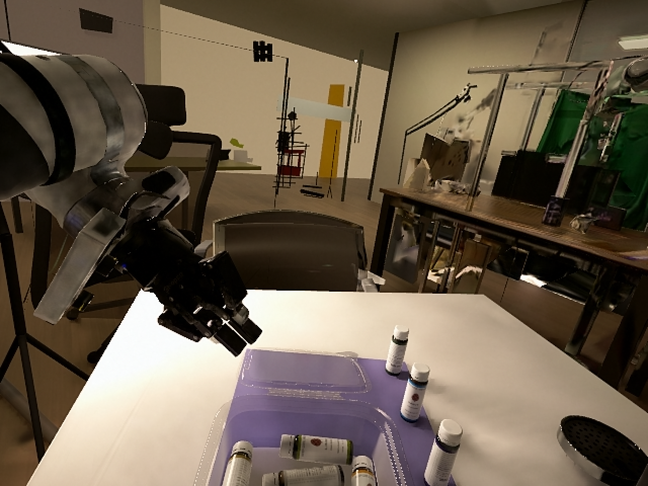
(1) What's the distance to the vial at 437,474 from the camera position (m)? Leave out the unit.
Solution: 0.355
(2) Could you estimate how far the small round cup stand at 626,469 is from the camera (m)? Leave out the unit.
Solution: 0.394
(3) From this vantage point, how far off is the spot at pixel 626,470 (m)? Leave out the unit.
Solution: 0.392
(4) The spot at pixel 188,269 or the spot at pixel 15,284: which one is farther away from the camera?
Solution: spot at pixel 15,284
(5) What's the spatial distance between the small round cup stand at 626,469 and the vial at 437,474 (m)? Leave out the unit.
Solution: 0.229
